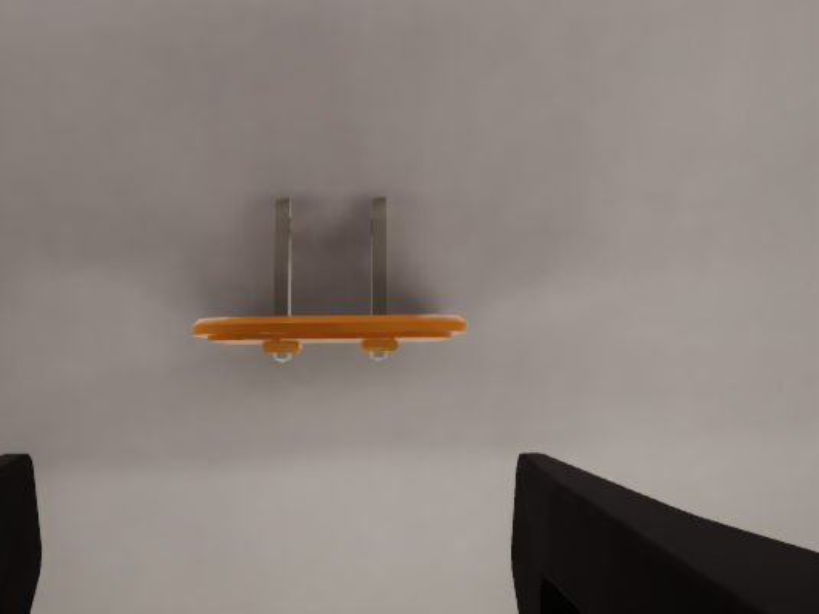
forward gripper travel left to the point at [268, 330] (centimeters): 0.9
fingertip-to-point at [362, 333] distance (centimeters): 2.2
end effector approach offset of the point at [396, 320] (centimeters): 0.9
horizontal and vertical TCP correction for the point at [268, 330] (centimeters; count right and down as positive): [-0.1, -1.7]
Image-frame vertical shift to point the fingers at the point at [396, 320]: up
